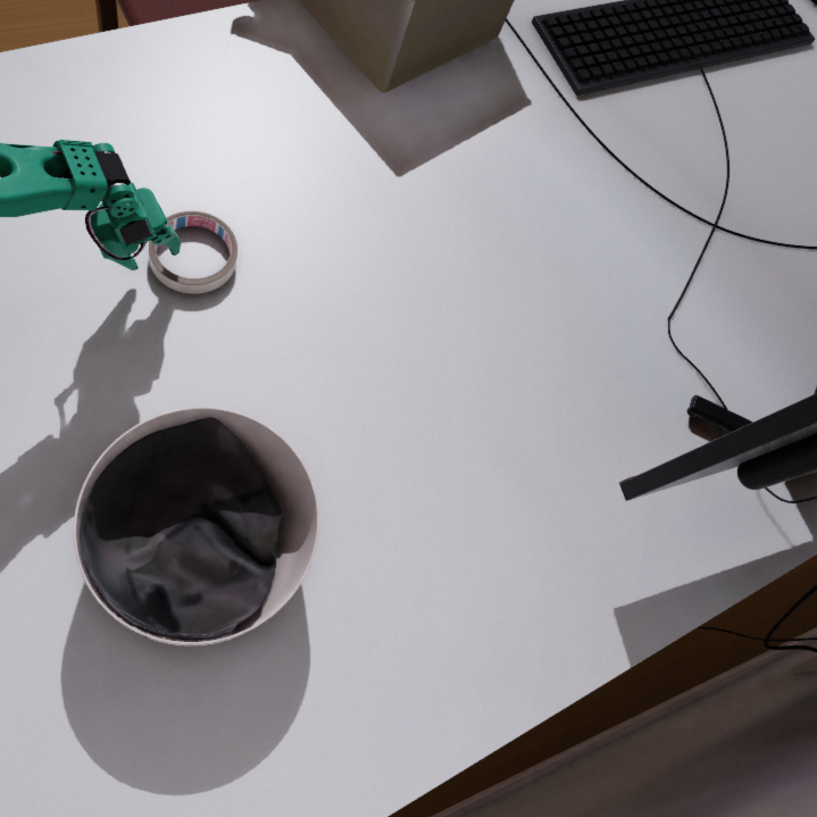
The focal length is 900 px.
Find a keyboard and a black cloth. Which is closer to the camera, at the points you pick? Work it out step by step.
Keyboard: at (701, 24), depth: about 128.2 cm
Black cloth: at (197, 527), depth: about 81.4 cm
Comparison: 81.4 < 128.2
Answer: black cloth
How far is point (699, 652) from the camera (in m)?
1.618
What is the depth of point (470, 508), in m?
0.897
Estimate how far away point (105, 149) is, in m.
0.764
